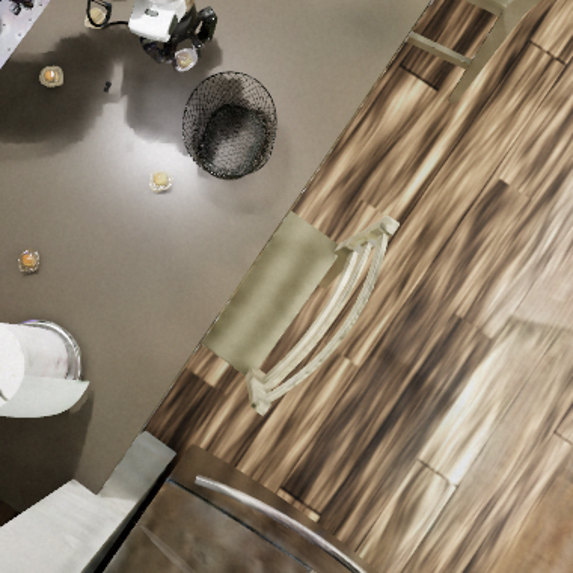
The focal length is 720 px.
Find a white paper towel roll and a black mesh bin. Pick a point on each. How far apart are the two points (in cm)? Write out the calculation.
White paper towel roll: at (17, 355), depth ≈ 108.5 cm
Black mesh bin: at (252, 162), depth ≈ 142.2 cm
Gap in the image plane ≈ 49.6 cm
Depth gap = 142.2 − 108.5 = 33.7 cm
Straight-line distance = √(gap in the image plane² + depth gap²) = √(49.6² + 33.7²) = 60.0 cm
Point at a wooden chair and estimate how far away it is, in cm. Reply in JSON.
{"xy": [237, 327], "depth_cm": 168.5}
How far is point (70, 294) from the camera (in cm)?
139.9
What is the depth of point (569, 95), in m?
2.384
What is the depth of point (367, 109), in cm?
237.9
